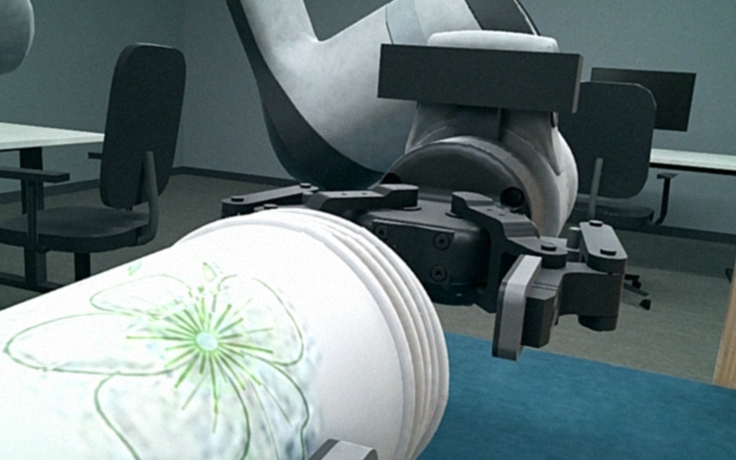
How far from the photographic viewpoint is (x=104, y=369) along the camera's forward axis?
7.8 cm

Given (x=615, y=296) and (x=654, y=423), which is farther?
(x=654, y=423)

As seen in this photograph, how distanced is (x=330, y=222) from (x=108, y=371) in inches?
2.77

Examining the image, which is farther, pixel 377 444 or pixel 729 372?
pixel 729 372

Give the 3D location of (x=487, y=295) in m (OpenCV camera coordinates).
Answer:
(0.043, 0.023, 0.244)

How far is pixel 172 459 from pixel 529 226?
18.1 cm

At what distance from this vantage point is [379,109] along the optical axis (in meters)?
0.409

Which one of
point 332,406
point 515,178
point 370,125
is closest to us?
point 332,406

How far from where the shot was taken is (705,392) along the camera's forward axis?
0.737 meters

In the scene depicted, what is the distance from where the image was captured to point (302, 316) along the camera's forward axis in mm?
109

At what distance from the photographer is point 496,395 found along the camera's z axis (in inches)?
27.42

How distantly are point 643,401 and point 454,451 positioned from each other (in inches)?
9.50

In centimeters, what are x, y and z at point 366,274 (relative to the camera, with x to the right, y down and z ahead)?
(0.0, 0.8, 12.8)

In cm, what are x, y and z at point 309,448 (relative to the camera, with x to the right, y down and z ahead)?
(-0.8, 3.1, 9.8)

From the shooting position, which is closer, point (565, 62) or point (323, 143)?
point (565, 62)

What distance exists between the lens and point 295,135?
1.401 feet

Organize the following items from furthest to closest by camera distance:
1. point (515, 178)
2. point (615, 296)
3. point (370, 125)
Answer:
point (370, 125) → point (515, 178) → point (615, 296)

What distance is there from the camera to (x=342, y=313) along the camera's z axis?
0.118 meters

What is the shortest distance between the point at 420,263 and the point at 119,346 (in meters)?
0.177

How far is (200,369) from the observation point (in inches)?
3.42

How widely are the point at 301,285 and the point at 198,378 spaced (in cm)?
3.2

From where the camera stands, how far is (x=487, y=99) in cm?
30.8

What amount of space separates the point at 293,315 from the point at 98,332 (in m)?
0.032
